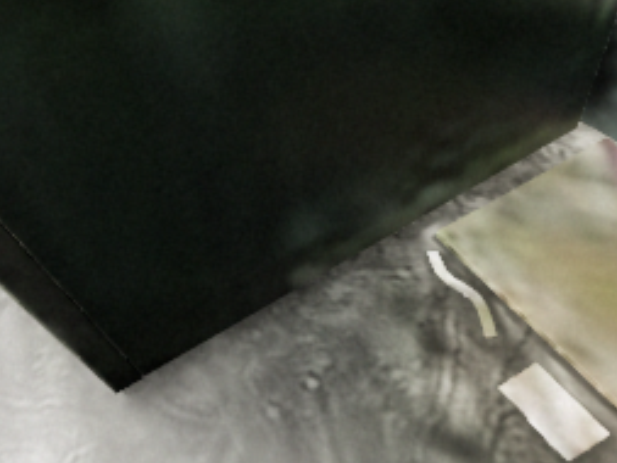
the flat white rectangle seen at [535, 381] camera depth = 354 millimetres.
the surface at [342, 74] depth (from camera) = 294 millimetres.
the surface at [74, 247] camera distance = 264 millimetres.
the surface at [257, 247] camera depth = 350 millimetres.
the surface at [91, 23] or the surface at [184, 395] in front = The surface at [91, 23].
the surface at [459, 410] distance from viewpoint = 349 millimetres.
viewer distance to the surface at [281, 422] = 353 millimetres.
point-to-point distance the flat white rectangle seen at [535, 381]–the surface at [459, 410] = 53 millimetres.
